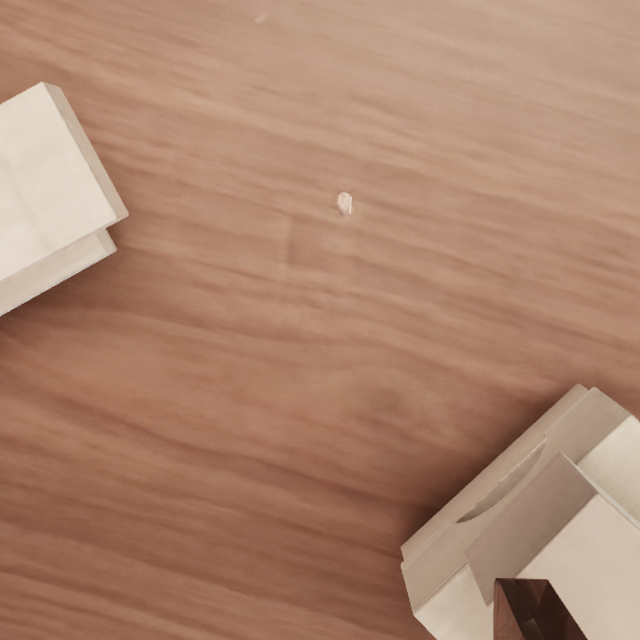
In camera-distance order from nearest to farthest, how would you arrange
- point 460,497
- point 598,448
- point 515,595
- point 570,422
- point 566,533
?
point 515,595, point 566,533, point 598,448, point 570,422, point 460,497

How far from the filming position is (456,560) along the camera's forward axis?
22.8 centimetres

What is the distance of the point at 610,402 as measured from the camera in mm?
231

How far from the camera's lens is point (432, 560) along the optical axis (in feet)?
0.78

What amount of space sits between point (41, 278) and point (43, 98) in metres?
0.06

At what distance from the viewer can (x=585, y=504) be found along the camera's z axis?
19.1 centimetres

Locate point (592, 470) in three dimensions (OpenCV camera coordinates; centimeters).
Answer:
(5.5, 3.0, 21.9)

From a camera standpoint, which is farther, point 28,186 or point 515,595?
point 28,186

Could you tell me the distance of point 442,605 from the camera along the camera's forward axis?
0.731ft

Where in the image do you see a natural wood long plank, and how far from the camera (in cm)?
(37, 146), 19.5 cm

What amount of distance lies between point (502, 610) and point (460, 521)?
0.371 feet

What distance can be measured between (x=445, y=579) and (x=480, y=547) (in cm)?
1.4

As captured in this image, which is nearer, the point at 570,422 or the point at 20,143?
the point at 20,143

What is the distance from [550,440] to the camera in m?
0.24

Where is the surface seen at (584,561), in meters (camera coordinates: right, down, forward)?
(0.047, 0.043, 0.192)

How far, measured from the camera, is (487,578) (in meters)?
0.20

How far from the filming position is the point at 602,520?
19.1 centimetres
